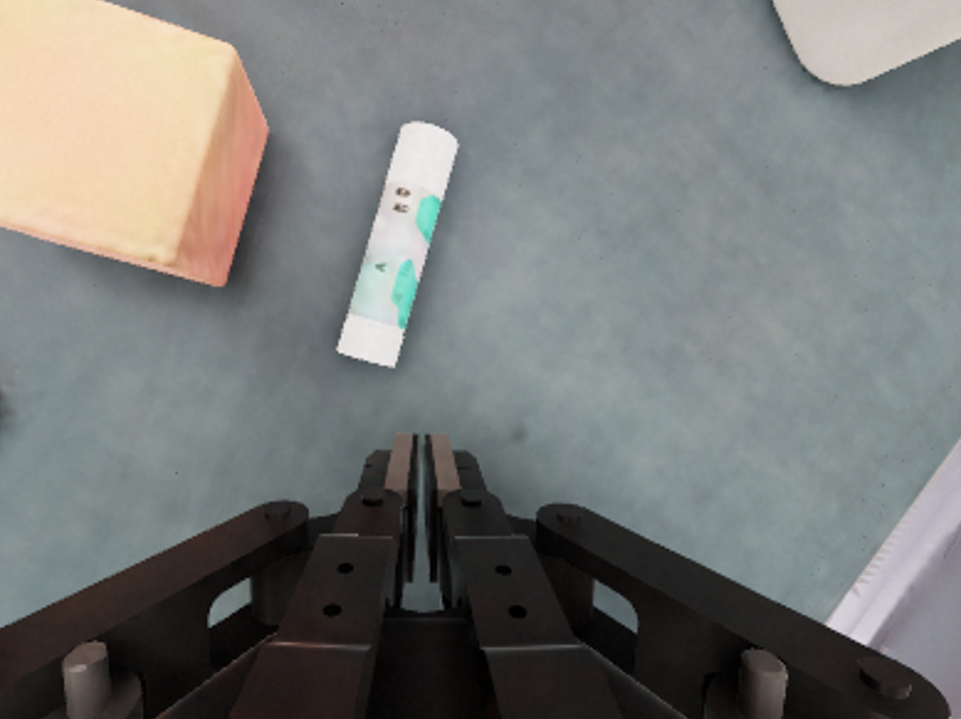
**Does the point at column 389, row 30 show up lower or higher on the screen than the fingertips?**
Higher

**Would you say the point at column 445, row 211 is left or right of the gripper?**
Right

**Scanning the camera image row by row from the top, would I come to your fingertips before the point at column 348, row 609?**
Yes

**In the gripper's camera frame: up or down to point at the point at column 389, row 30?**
Up

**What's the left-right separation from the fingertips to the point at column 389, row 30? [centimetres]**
1.4 cm left

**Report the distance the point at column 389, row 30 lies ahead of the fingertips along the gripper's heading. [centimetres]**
Approx. 10.4 cm

